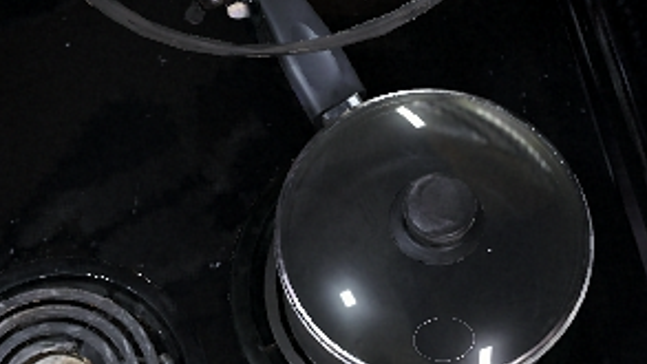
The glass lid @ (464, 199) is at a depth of eight hundred eighty-two millimetres.
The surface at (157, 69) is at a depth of one thousand seventy-five millimetres.
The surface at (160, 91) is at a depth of one thousand sixty-nine millimetres.
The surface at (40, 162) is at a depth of one thousand forty-seven millimetres.
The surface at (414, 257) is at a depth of eight hundred ninety-four millimetres.
